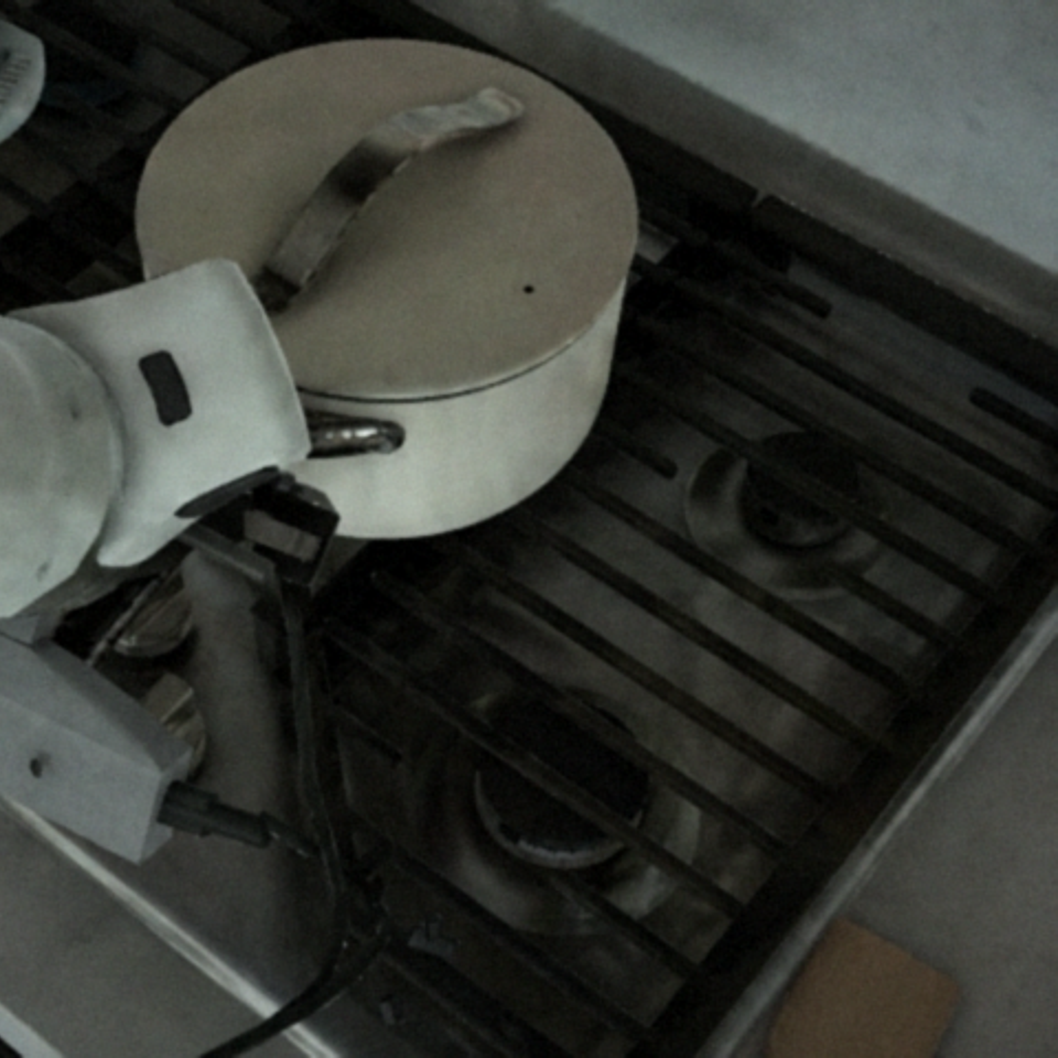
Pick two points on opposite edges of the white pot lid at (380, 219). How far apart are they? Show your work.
Actual size ≈ 20.0 cm
Edge pixels: (136, 219), (637, 219)
Apparent size = 637 - 136 = 501 px
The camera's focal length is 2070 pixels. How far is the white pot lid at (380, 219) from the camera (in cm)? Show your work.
Distance from the camera = focal length * actual size / apparent size = 2070 * 20.0 / 501 = 82.6 cm
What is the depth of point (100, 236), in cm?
108.2
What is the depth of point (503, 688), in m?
0.972
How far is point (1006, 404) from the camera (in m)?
1.010
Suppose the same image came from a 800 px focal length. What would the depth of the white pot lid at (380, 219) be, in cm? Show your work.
Distance from the camera = focal length * actual size / apparent size = 800 * 20.0 / 501 = 31.9 cm
